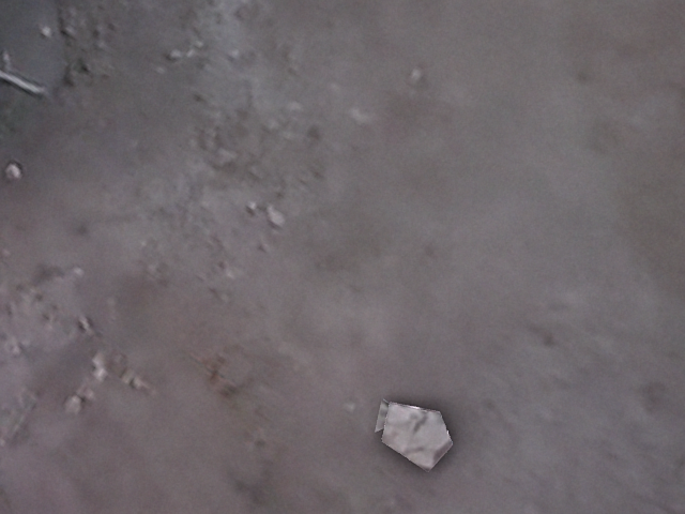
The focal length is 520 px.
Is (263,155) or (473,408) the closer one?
(473,408)

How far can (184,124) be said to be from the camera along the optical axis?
393 millimetres

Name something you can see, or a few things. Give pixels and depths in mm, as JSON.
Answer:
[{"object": "five-sided chip", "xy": [426, 442], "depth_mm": 327}]

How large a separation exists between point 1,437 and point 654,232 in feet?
1.548

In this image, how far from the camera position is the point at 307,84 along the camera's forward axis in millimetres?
381

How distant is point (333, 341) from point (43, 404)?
0.719 ft

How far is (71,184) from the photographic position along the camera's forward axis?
1.318 feet

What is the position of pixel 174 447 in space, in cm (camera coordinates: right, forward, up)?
(-11.5, 36.2, -13.1)

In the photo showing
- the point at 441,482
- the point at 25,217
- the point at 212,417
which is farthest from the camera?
the point at 25,217

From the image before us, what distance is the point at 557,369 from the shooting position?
32.8cm

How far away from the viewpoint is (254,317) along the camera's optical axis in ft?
1.196

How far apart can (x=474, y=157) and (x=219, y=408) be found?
0.243 metres

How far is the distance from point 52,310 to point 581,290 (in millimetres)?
372

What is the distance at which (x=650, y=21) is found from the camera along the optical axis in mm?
347

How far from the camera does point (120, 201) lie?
1.289 ft

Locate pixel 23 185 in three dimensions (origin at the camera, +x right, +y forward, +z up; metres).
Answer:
(-0.249, 0.409, 0.055)

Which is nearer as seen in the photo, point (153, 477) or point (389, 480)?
point (389, 480)

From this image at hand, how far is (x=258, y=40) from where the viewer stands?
392mm
